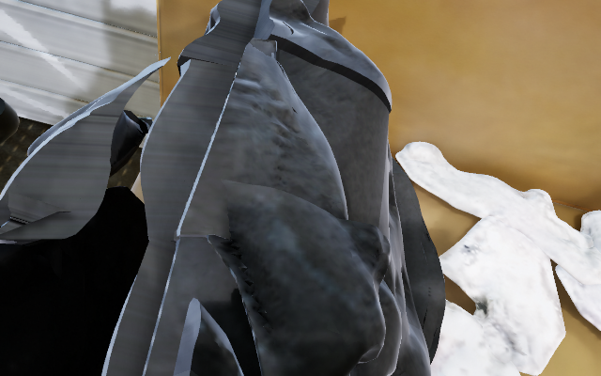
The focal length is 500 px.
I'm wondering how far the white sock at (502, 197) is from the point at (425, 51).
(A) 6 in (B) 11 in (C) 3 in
A
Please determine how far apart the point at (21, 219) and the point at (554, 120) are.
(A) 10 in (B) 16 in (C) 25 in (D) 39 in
B
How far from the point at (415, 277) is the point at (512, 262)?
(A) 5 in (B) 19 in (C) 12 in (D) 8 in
A
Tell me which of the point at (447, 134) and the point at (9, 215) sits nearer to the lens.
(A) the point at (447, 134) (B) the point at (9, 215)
B
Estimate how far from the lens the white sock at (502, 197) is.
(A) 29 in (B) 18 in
B
